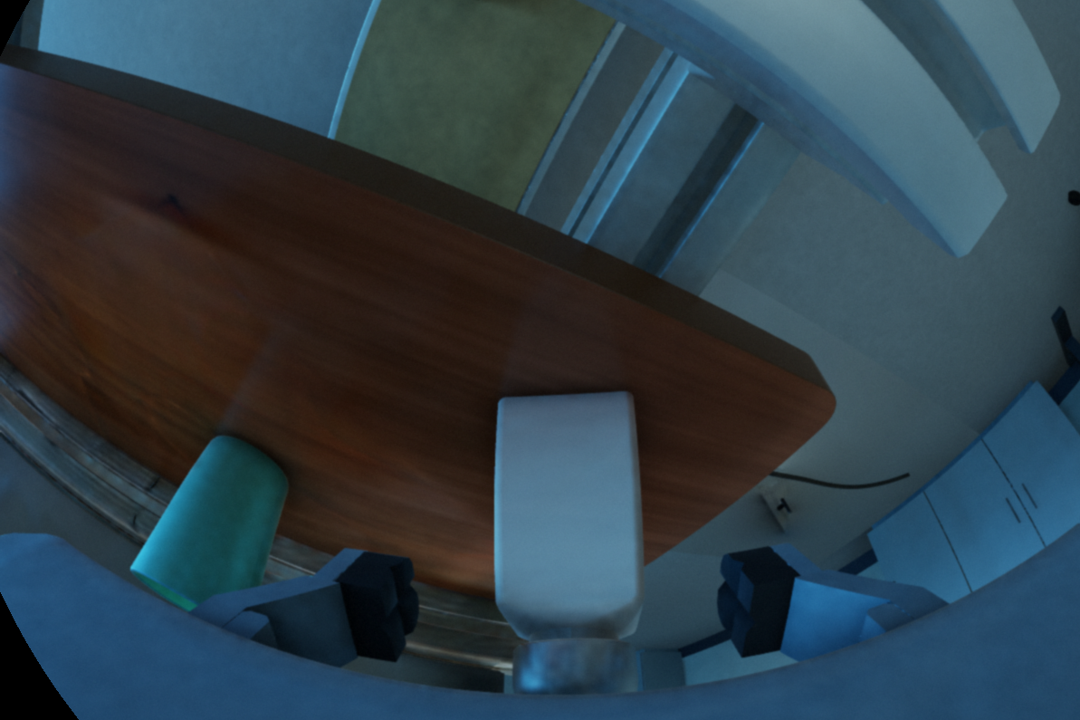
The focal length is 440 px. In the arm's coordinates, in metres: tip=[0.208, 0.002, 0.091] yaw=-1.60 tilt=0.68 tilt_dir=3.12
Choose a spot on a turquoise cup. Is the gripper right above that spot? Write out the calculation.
Turquoise cup: pixel (196, 564)
Where the gripper would land: (564, 420)
Offset right in the picture ≈ -0.115 m
Offset up in the picture ≈ -0.017 m
Picture right, in the arm's axes = (cos(yaw), sin(yaw)) = (cos(-1.60), sin(-1.60)) = (-0.029, -1.000)
Picture up, in the arm's axes = (-sin(yaw), cos(yaw)) = (1.000, -0.029)
Move = offset right × picture right + offset up × picture up = -0.115 × (-0.029, -1.000) + (-0.017) × (1.000, -0.029) = (-0.014, 0.115) m
New position = tip + move = (0.208, 0.002) + (-0.014, 0.115) = (0.194, 0.117) m
Length of the move = √((-0.014)² + 0.115²) = 0.116 m
Lined up (within 0.02 m)? 0.116 ≥ 0.02, so no
